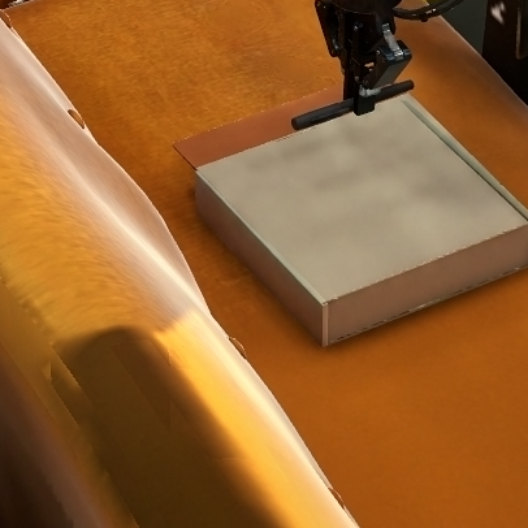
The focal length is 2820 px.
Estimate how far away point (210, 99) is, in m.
2.960
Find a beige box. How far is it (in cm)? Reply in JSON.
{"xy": [371, 189], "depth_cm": 274.3}
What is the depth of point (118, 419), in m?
1.917
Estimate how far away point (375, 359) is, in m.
2.620
